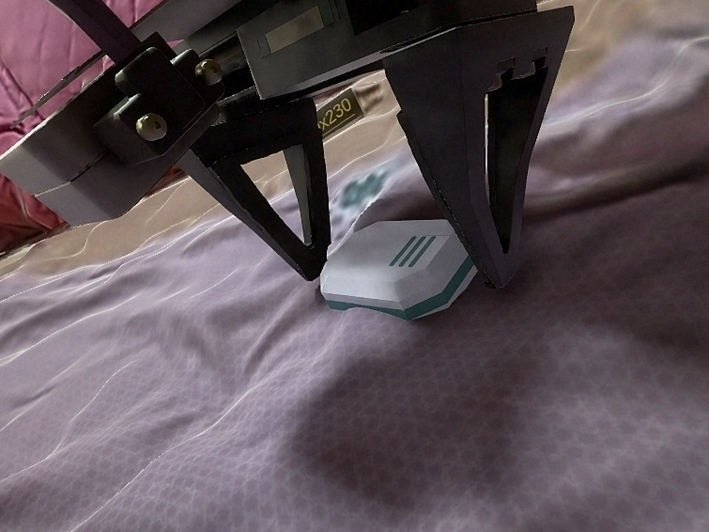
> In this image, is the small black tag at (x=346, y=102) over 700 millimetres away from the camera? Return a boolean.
False
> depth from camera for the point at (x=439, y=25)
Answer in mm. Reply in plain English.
The point at (x=439, y=25) sits about 99 millimetres away.
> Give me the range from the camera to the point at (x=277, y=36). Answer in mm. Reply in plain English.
Approximately 129 millimetres.
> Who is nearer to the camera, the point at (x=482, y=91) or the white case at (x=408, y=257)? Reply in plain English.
The point at (x=482, y=91), I think.
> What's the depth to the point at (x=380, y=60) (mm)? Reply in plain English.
Maybe 182 millimetres.
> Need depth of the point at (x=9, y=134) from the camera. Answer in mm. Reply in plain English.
Close to 775 millimetres.
